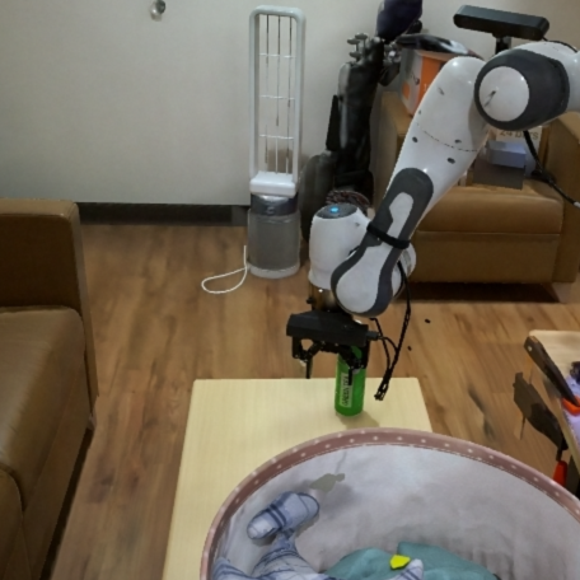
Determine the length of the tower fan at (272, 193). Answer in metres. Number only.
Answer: 1.02
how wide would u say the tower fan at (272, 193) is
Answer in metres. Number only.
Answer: 0.19
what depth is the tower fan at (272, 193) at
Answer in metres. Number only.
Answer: 2.91
